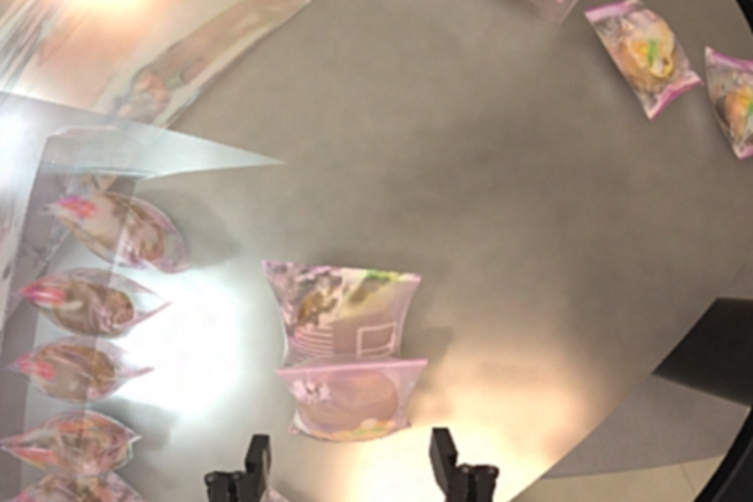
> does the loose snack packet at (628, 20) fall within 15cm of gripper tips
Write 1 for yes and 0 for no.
0
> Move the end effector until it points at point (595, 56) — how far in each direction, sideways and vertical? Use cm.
right by 17.9, up by 19.5
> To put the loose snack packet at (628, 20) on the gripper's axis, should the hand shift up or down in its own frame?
up
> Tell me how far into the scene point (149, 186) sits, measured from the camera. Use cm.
28.1
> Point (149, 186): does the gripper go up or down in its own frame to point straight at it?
up
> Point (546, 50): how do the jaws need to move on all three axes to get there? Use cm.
right by 13.8, up by 19.3, forward by 14.8
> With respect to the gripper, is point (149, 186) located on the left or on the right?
left
